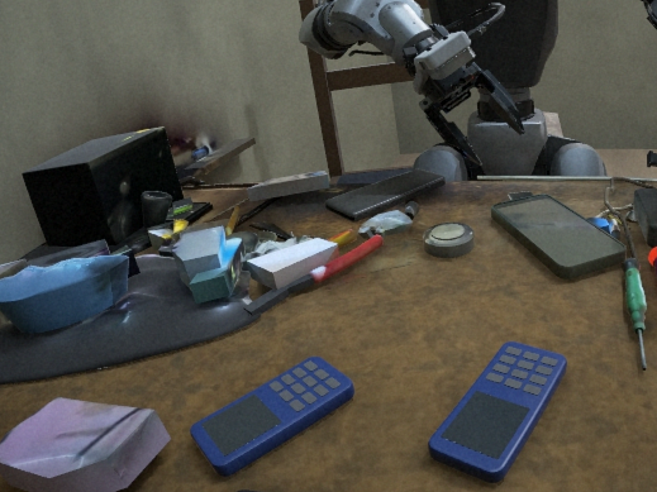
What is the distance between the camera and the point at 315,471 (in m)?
0.274

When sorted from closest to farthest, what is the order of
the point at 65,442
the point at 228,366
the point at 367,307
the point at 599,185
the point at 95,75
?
the point at 65,442 → the point at 228,366 → the point at 367,307 → the point at 599,185 → the point at 95,75

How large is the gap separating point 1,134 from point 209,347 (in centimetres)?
68.2

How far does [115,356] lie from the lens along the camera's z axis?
0.410 m

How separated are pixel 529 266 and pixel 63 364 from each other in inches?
17.90

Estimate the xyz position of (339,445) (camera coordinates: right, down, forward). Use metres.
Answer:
(0.006, 0.126, 0.289)

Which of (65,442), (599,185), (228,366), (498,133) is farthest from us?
(498,133)

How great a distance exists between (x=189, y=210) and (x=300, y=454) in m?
0.515

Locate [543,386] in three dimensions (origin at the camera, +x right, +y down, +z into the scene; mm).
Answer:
(135, 90, 277)

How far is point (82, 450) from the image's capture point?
256 mm

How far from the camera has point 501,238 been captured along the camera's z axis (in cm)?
49.0

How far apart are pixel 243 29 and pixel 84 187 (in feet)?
3.495

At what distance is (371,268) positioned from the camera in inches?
19.11

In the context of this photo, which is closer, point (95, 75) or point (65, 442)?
point (65, 442)

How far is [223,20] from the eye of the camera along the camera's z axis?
1380 millimetres

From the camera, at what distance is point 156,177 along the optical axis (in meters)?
0.731

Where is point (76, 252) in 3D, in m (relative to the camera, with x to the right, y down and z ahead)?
(-0.319, 0.010, 0.560)

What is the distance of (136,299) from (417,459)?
1.120ft

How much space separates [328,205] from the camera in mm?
636

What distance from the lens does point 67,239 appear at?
705 mm

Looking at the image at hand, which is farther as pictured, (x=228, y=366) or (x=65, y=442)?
(x=228, y=366)

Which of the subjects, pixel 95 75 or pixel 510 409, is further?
pixel 95 75

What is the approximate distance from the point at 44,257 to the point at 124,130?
579 mm
